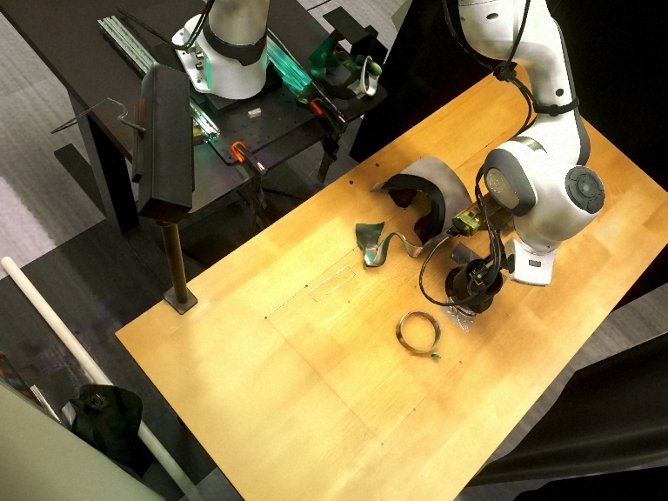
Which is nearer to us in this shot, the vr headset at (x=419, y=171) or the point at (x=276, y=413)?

The point at (x=276, y=413)

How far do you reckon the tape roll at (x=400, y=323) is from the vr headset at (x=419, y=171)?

32.8 centimeters

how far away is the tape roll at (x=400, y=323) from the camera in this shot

105.9 centimeters

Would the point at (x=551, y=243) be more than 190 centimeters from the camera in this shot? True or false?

False

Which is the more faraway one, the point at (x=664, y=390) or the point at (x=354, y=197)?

The point at (x=664, y=390)

